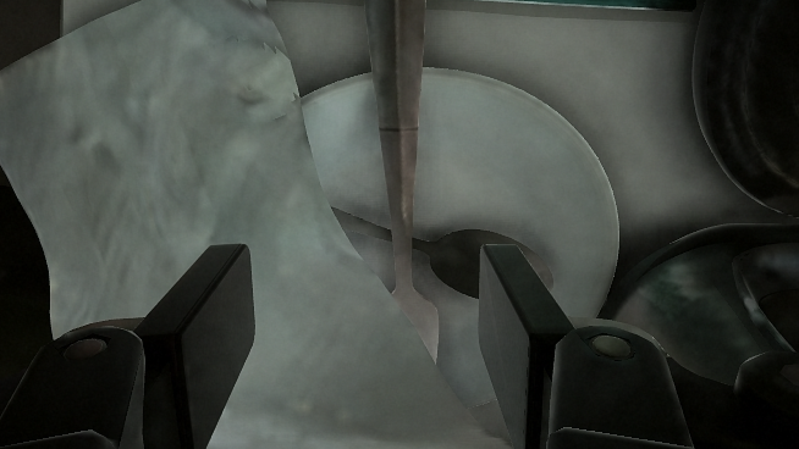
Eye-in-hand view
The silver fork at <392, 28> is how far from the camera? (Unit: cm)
~18.8 centimetres
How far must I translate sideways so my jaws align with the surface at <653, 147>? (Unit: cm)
11.3 centimetres to the right
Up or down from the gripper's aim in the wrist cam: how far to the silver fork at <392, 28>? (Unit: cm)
5.3 centimetres up
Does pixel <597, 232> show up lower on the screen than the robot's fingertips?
no
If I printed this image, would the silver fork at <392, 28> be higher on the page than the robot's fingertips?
yes
